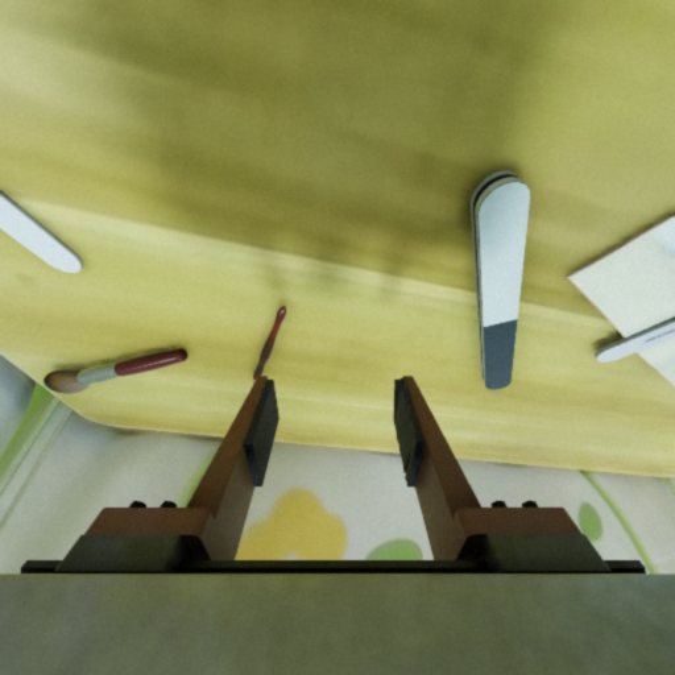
Say the depth of the surface at [203, 149]. (Unit: cm)
Answer: about 10.7 centimetres
Ranking the light grey nail file at [609, 353] and the red handled powder brush at [71, 384] by distance from the camera, which comes out farther?
Answer: the red handled powder brush
How far is the surface at [564, 98] from me, looking through this camera in cm?
Answer: about 9.3 centimetres
Between the light grey nail file at [609, 353] and the surface at [248, 50], what's the distance in cm?
Answer: about 26.8 centimetres
